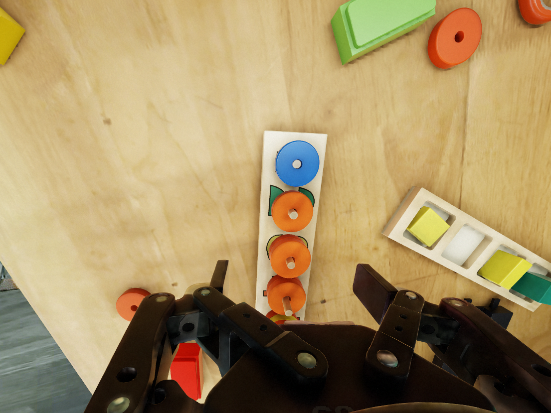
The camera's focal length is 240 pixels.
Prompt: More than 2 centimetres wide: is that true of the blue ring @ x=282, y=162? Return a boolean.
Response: True

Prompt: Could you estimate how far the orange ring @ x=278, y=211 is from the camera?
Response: About 20.8 centimetres

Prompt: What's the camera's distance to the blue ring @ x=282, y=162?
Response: About 19.5 centimetres

